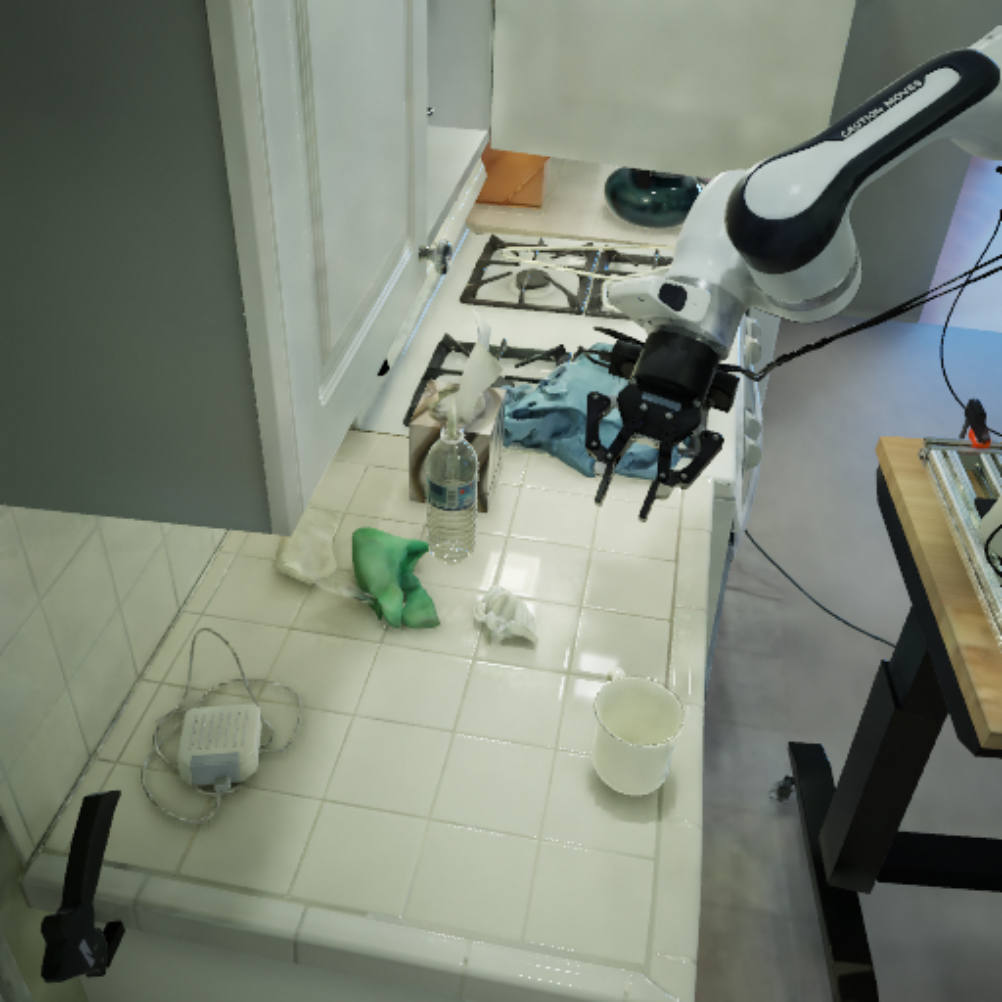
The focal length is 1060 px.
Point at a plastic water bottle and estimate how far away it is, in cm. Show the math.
Location: (456, 466)
Opposite edges: (426, 494), (477, 494)
Size in the image = 477 - 426 = 51 px
Actual size ≈ 6.1 cm
Depth = focal length · actual size / size in the image = 1060 · 6.1 / 51 = 126.8 cm
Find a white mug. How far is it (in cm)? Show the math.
Location: (631, 723)
Opposite edges: (614, 788), (650, 681)
Size in the image = √((650 - 614)² + (788 - 681)²) = 113 px
Actual size ≈ 11.2 cm
Depth = focal length · actual size / size in the image = 1060 · 11.2 / 113 = 105.1 cm
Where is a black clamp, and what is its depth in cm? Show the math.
Location: (73, 942)
Opposite edges: (83, 798), (83, 974)
Size in the image = 974 - 798 = 176 px
Actual size ≈ 15.3 cm
Depth = focal length · actual size / size in the image = 1060 · 15.3 / 176 = 92.1 cm
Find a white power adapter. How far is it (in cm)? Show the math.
Location: (235, 728)
Opposite edges: (178, 748), (257, 748)
Size in the image = 257 - 178 = 79 px
Actual size ≈ 8.1 cm
Depth = focal length · actual size / size in the image = 1060 · 8.1 / 79 = 108.7 cm
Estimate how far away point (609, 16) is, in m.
1.127
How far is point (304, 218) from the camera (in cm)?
60.5
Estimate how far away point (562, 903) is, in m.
0.985
